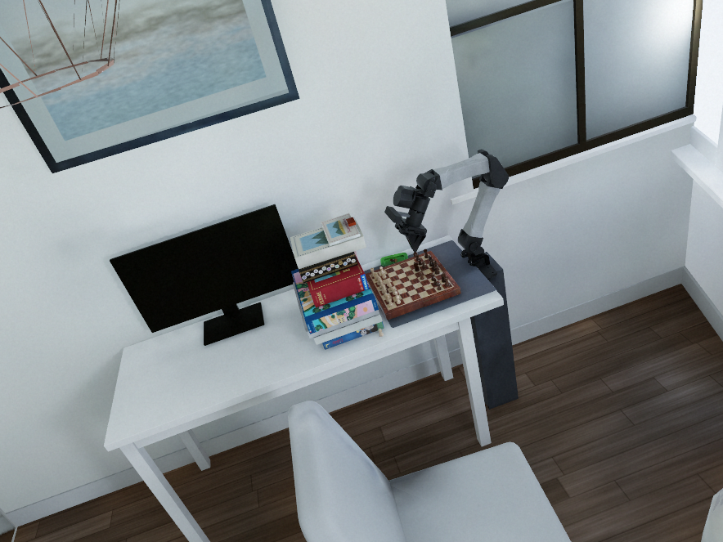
closest to lens, the point at x=593, y=127 or the puzzle box located at x=321, y=320 ... the puzzle box located at x=321, y=320
the thick white book located at x=310, y=253 ↔ the red game box located at x=325, y=284 distance ... 0.11 metres
the thick white book located at x=310, y=253 camera range ... 1.79 metres
direct distance the grey desk mat located at x=469, y=281–the black game box located at x=345, y=262 ... 0.48 metres
the point at x=233, y=361 distance from the puzzle box located at x=321, y=320 ... 0.40 metres
the black game box located at x=345, y=262 depth (from camera) ... 1.82 metres
